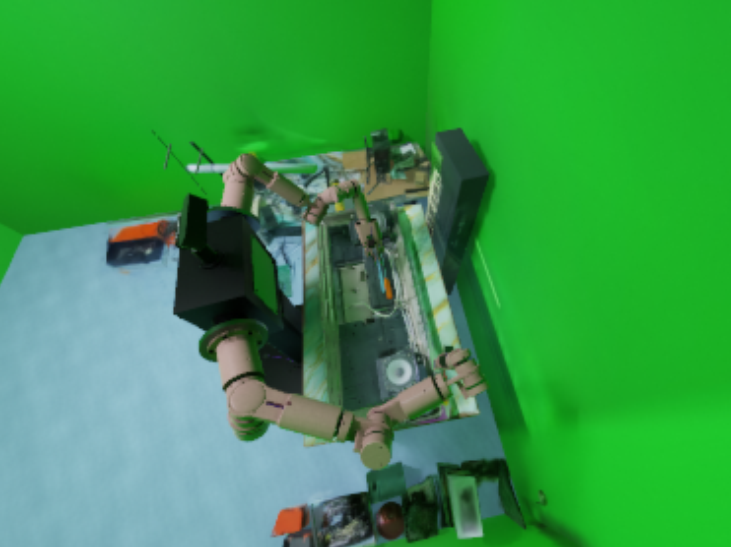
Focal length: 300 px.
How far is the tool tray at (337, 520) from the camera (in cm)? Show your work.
Physical span ≈ 31.1 cm
Edges: (311, 529), (374, 518)
Apparent span = sqrt((374 - 311)^2 + (529 - 518)^2) = 64 px
Depth = focal length * physical span / apparent span = 300 * 31.1 / 64 = 145.8 cm
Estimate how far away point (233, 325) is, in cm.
76.0
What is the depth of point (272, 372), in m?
1.576
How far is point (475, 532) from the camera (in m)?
1.032
